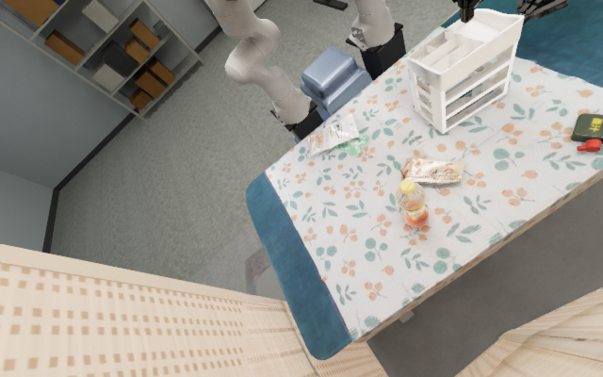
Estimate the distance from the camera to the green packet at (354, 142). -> 965 mm or so.
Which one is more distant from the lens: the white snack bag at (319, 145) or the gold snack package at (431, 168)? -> The white snack bag lies farther out.
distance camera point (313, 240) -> The camera is 876 mm from point (313, 240).
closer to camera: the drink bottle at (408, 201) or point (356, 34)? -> Pretty sure it's the drink bottle at (408, 201).
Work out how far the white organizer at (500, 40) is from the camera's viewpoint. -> The white organizer at (500, 40) sits about 616 mm away.
